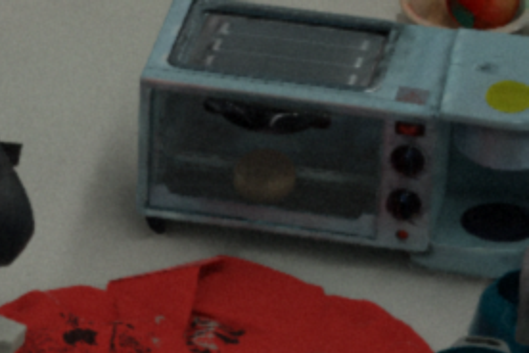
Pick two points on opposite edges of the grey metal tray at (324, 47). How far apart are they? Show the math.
Actual span ≈ 22.7 cm
Edge pixels: (180, 30), (390, 58)
Span in pixels = √((390 − 180)² + (58 − 30)²) = 212 px
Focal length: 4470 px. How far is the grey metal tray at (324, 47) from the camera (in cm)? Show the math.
Depth = focal length × actual span / span in pixels = 4470 × 22.7 / 212 = 478.6 cm
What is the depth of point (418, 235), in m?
4.748
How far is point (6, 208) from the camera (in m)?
4.105
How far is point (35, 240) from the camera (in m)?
4.839
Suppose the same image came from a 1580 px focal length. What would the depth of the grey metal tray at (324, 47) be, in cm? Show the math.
Depth = focal length × actual span / span in pixels = 1580 × 22.7 / 212 = 169.2 cm
